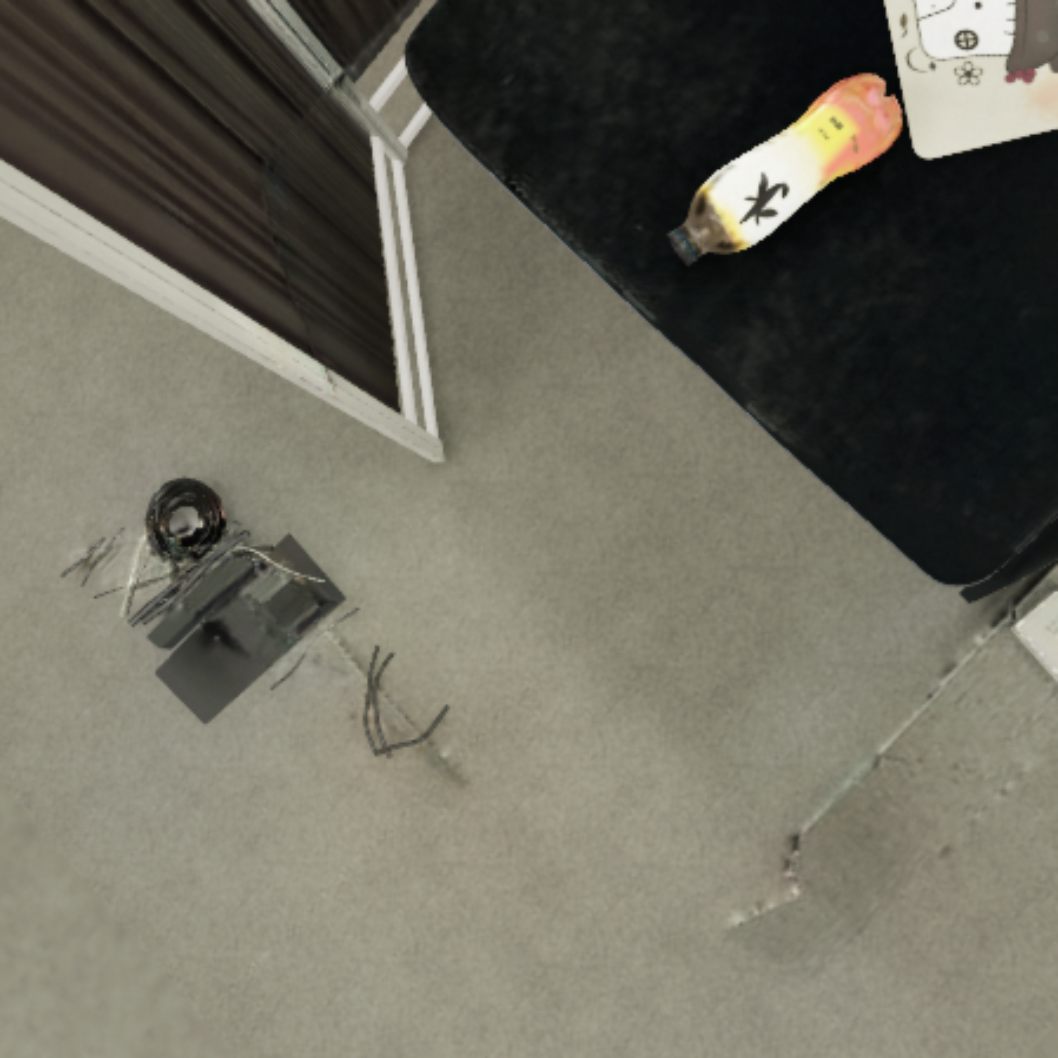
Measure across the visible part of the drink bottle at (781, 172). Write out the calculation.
Actual span ≈ 19.5 cm
Edges: (688, 240), (889, 96)
Apparent span = sqrt((889 - 688)^2 + (240 - 96)^2) = 247 px
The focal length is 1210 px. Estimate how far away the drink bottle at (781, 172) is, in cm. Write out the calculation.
Distance = focal length * actual span / apparent span = 1210 * 19.5 / 247 = 95.5 cm
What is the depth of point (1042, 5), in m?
1.01
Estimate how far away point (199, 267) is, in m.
1.20
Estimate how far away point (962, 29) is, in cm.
101.8
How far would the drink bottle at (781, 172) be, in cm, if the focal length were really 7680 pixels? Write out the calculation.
Distance = focal length * actual span / apparent span = 7680 * 19.5 / 247 = 606.3 cm
